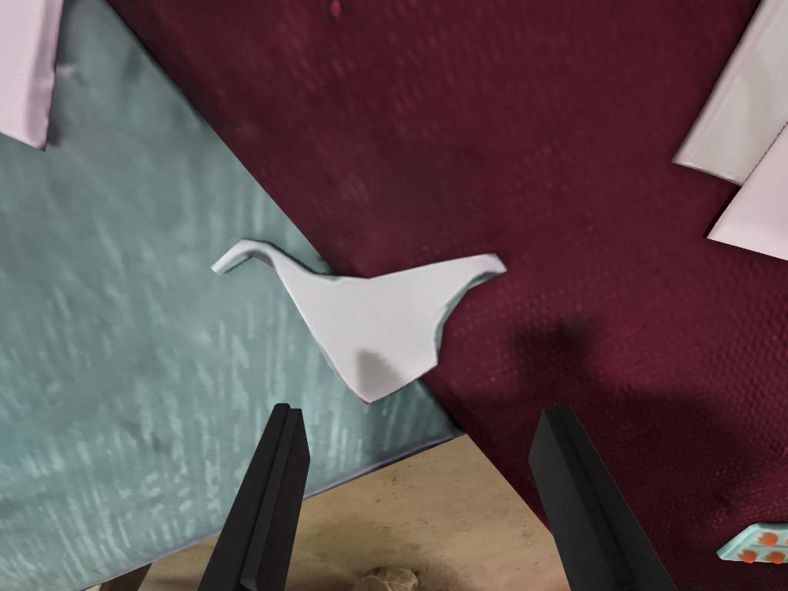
The left-right offset of the spot at pixel (625, 442) with respect to the end effector is 0.101 m to the right.
The lateral shift required before the jaws line up with the white curved fabric scrap at (341, 311) is 0.027 m to the left.
Looking down the gripper's axis, the fingertips are behind the white curved fabric scrap at (341, 311) by 0.045 m.
The approach depth from the fingertips to the blister pack at (768, 538) is about 0.041 m.
The gap from the gripper tips to the spot at pixel (87, 420) is around 0.161 m.
